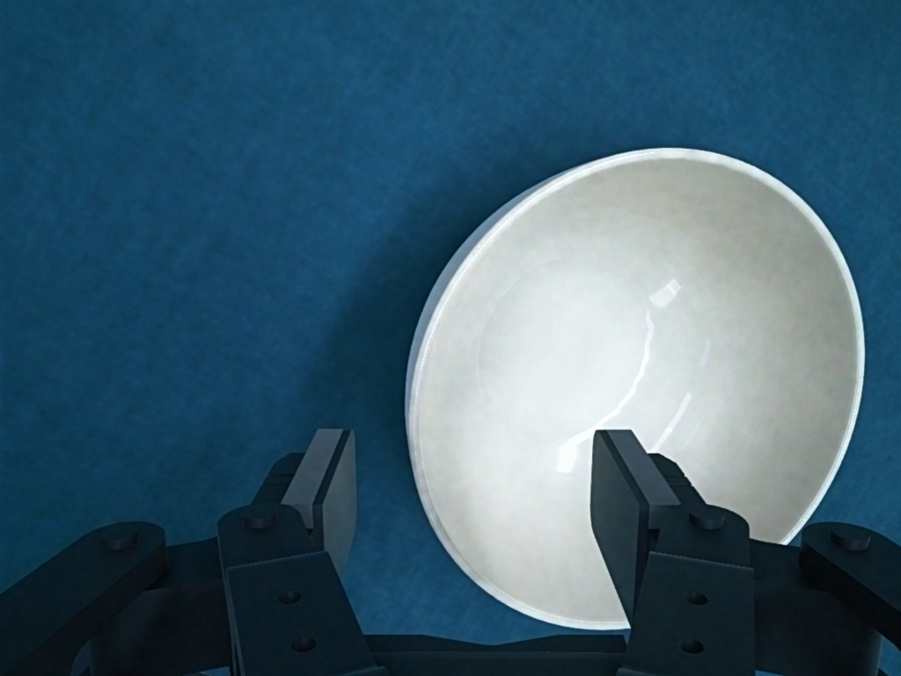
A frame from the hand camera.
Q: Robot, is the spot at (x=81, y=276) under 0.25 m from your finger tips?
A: Yes
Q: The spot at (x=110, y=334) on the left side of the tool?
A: Yes
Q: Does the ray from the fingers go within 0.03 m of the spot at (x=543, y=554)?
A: No
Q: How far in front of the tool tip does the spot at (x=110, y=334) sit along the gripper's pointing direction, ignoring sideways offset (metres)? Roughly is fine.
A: 0.06
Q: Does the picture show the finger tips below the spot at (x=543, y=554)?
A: No
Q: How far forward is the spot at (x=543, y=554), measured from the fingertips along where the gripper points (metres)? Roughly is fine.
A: 0.05
